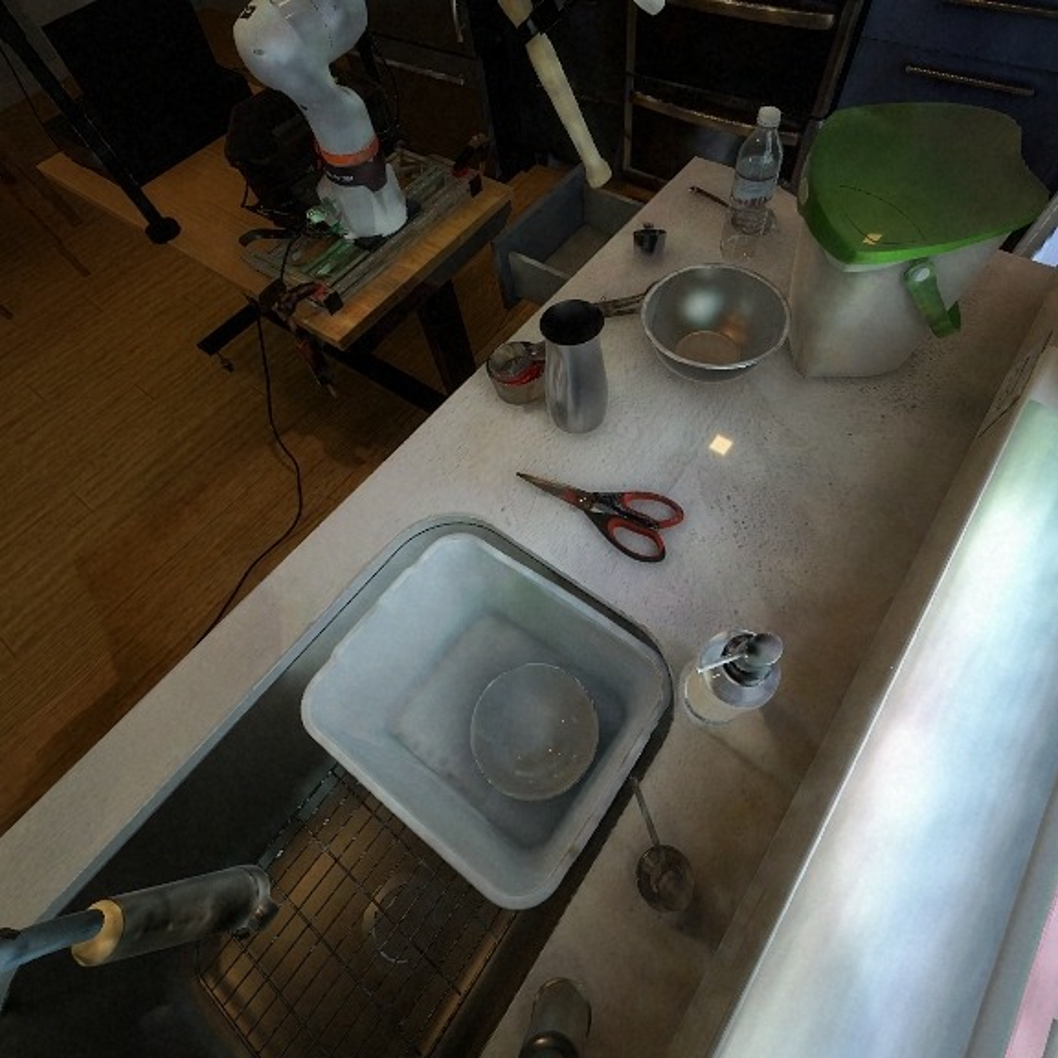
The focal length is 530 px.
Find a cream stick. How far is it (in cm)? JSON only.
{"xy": [572, 120], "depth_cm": 83.4}
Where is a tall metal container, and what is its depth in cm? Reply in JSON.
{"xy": [564, 348], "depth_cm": 58.7}
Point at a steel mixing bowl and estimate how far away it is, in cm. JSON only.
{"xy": [724, 333], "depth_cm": 78.4}
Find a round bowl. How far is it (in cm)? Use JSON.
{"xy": [520, 761], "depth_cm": 73.1}
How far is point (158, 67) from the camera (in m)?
1.300
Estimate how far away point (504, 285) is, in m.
1.066
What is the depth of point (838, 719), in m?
0.520
